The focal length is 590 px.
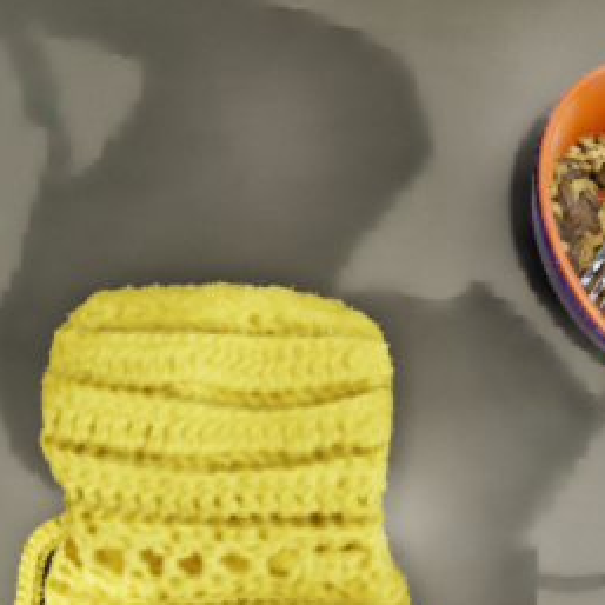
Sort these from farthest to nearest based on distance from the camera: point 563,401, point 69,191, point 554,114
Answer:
point 69,191, point 563,401, point 554,114

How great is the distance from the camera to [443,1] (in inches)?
10.71

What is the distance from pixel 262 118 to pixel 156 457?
156 millimetres

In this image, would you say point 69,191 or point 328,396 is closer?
point 328,396

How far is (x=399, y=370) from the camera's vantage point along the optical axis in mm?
232

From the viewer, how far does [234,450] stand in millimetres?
202

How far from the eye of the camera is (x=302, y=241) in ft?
0.810

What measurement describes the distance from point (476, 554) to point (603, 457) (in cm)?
6.9

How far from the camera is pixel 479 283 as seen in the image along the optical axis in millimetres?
238

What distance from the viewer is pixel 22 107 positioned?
275mm

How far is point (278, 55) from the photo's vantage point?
26.9cm

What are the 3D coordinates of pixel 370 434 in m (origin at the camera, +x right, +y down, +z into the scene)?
(0.024, 0.047, 0.205)

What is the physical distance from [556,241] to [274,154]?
0.128 metres

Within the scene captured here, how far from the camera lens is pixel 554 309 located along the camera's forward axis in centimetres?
23.3

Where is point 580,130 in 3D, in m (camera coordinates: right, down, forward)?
(0.117, -0.078, 0.227)

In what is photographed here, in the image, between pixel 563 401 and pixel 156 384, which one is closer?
pixel 156 384

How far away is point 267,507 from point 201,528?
25 millimetres

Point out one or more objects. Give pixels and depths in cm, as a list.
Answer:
- yellow knitted cloth (276, 408): 20.8 cm
